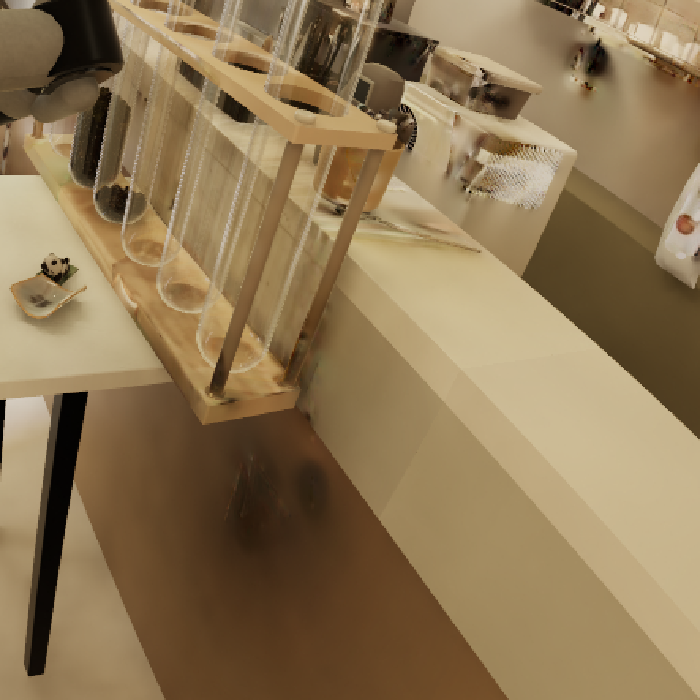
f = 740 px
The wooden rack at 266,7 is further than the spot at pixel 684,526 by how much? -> By about 0.122 metres.
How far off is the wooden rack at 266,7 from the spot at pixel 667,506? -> About 0.703 metres, straight-line.
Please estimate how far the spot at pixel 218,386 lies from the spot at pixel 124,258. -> approx 0.334 metres
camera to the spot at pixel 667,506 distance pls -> I'd estimate 0.696 metres.
